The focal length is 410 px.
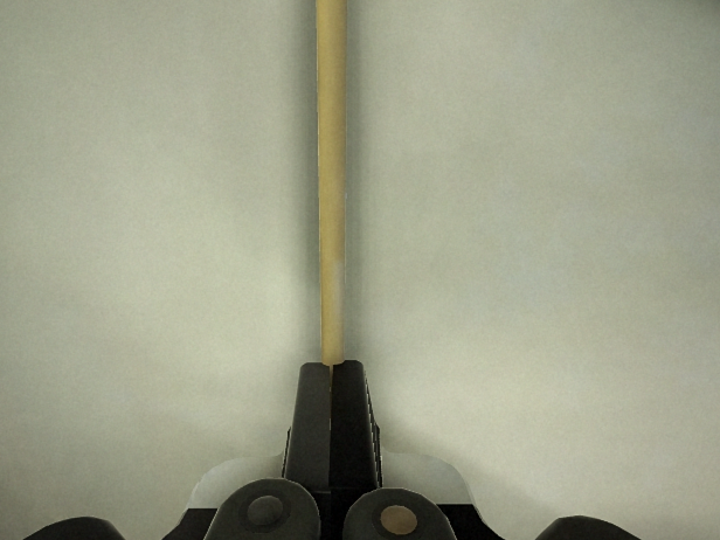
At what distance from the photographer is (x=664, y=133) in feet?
0.31

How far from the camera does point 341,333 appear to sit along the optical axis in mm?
81

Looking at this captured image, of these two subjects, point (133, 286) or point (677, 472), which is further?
point (677, 472)

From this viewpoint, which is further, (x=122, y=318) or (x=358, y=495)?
(x=122, y=318)

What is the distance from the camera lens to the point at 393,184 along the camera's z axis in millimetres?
93

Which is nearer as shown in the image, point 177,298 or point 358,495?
point 358,495

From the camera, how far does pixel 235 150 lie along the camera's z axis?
89mm

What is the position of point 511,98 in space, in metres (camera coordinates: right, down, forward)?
(0.031, -0.036, 0.090)

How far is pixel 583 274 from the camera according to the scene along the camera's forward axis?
0.10 m

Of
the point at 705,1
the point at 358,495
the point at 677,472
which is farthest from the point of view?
the point at 677,472

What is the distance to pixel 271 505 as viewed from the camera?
1.73 inches

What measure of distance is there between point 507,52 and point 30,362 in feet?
0.43

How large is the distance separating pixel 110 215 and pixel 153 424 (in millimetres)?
55

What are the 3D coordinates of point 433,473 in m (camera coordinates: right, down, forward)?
(0.010, 0.029, 0.057)

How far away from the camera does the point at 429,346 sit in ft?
0.34

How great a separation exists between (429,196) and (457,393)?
5.0cm

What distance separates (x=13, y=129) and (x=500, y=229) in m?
0.11

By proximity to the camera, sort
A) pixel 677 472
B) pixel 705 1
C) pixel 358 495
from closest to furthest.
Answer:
pixel 358 495, pixel 705 1, pixel 677 472

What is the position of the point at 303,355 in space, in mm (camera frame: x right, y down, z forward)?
(-14, 22, 101)

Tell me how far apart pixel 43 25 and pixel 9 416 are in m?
0.09

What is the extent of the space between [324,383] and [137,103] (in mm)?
70

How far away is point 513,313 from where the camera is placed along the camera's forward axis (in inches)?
3.99

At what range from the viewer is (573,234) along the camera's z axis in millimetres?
98
